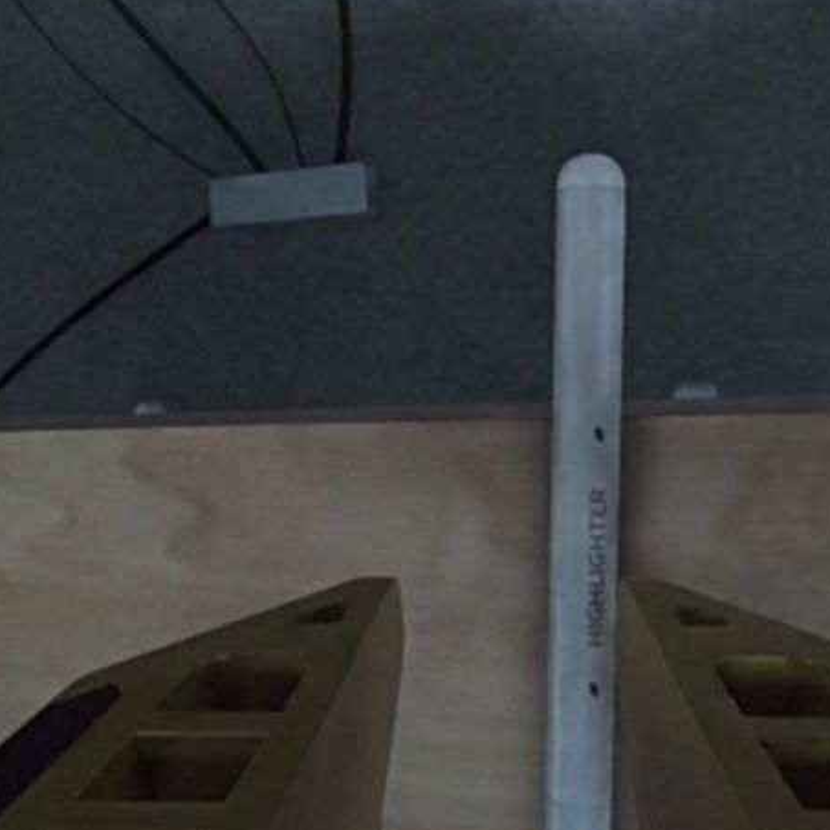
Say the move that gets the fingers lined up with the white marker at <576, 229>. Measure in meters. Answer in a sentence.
In the plane at right angles to the fingers, the tool must move to align with the white marker at <576, 229> by 0.01 meters to the right and 0.04 meters up.
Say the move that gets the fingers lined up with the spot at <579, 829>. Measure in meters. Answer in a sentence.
In the plane at right angles to the fingers, the tool must move to align with the spot at <579, 829> by 0.01 meters to the right and 0.06 meters down.
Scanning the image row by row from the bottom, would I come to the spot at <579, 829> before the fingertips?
Yes.
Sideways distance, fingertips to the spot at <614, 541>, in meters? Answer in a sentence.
I need to move sideways to line up with the spot at <614, 541>, and the move is 0.02 meters to the right.
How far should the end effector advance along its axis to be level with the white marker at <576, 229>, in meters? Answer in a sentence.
The remaining forward travel before the fingers are even with the white marker at <576, 229> is 0.05 meters.
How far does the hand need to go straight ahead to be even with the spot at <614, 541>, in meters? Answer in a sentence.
To be level with the spot at <614, 541>, the gripper must still advance 0.03 meters.
